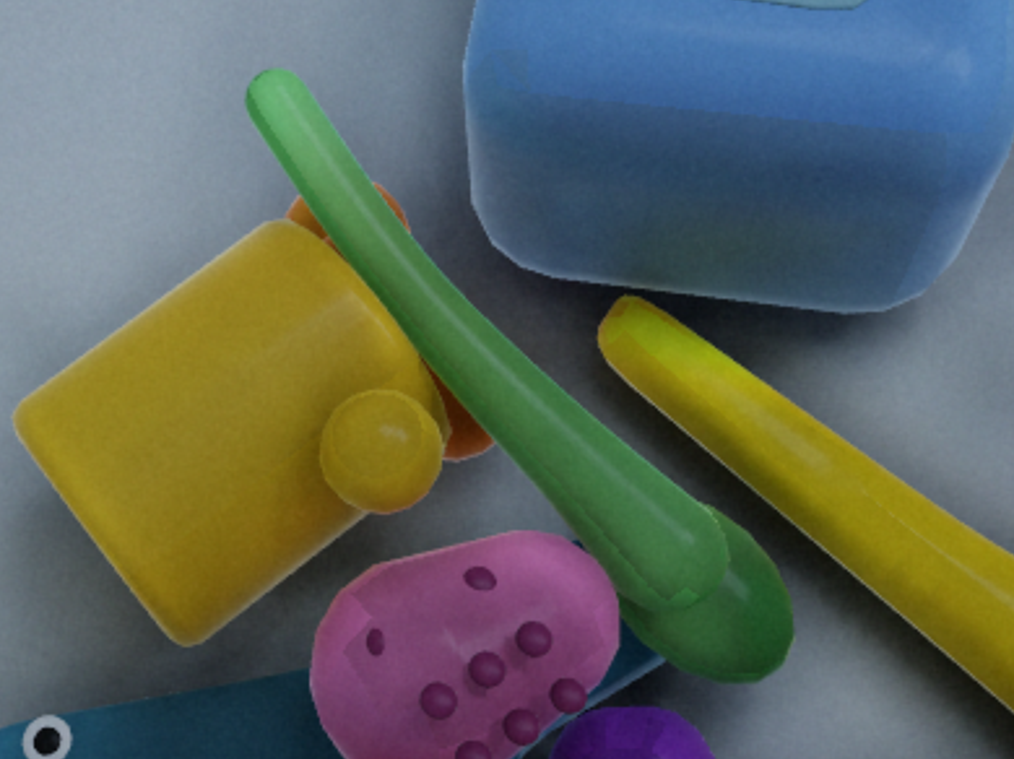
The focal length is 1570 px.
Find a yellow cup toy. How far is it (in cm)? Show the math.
Location: (245, 354)
Edge pixels: (95, 542), (395, 321)
Size in pixels = √((395 - 95)² + (542 - 321)²) = 373 px
Physical size ≈ 4.8 cm
Depth = focal length · physical size / size in pixels = 1570 · 4.8 / 373 = 20.2 cm
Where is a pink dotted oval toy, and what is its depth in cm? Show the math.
Location: (529, 627)
Edge pixels: (315, 702), (618, 626)
Size in pixels = √((618 - 315)² + (702 - 626)²) = 312 px
Physical size ≈ 3.9 cm
Depth = focal length · physical size / size in pixels = 1570 · 3.9 / 312 = 19.6 cm
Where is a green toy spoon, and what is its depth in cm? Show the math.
Location: (661, 552)
Edge pixels: (280, 167), (777, 671)
Size in pixels = √((777 - 280)² + (671 - 167)²) = 708 px
Physical size ≈ 9.2 cm
Depth = focal length · physical size / size in pixels = 1570 · 9.2 / 708 = 20.4 cm
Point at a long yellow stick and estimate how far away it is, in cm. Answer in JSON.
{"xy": [809, 471], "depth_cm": 21.6}
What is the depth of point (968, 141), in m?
0.193
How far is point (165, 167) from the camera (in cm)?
26.8
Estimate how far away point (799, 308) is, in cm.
24.1
